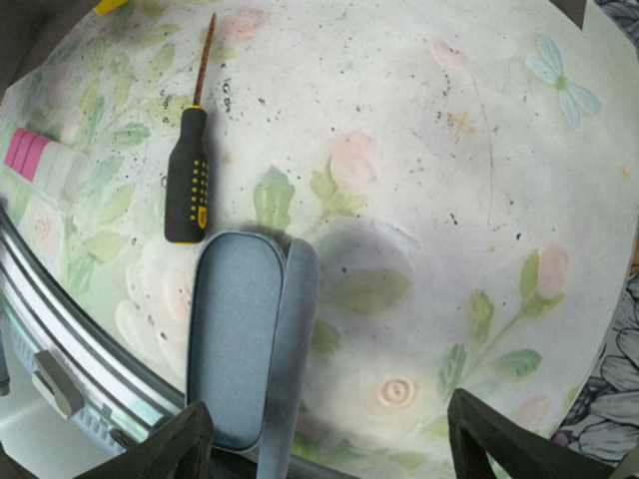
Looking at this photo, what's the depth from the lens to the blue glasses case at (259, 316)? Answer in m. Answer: 0.184 metres.
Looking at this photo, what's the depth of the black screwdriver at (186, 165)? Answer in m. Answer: 0.163 metres.
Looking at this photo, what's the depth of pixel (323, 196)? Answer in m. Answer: 0.188 metres.
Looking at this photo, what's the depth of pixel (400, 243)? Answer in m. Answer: 0.186 metres.
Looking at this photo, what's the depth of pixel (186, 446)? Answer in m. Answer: 0.066 metres.
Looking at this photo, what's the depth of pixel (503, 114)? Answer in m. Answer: 0.188 metres.
